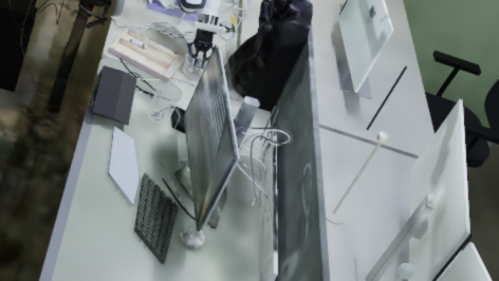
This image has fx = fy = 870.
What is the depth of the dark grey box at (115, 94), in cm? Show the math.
Physical size ~ 14.8 cm
Edges: (97, 90), (133, 99)
Size in pixels = sqrt((133 - 97)**2 + (99 - 90)**2) = 37 px
Depth = focal length * physical size / size in pixels = 870 * 14.8 / 37 = 348.0 cm
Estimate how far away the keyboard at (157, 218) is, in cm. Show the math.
Physical size ~ 13.7 cm
Edges: (136, 215), (174, 221)
Size in pixels = sqrt((174 - 136)**2 + (221 - 215)**2) = 38 px
Depth = focal length * physical size / size in pixels = 870 * 13.7 / 38 = 313.7 cm
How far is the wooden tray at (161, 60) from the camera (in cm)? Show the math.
Physical size ~ 29.5 cm
Edges: (116, 39), (176, 70)
Size in pixels = sqrt((176 - 116)**2 + (70 - 39)**2) = 68 px
Depth = focal length * physical size / size in pixels = 870 * 29.5 / 68 = 377.4 cm
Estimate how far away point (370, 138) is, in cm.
382.4
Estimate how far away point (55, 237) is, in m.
2.836
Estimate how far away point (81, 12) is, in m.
4.288
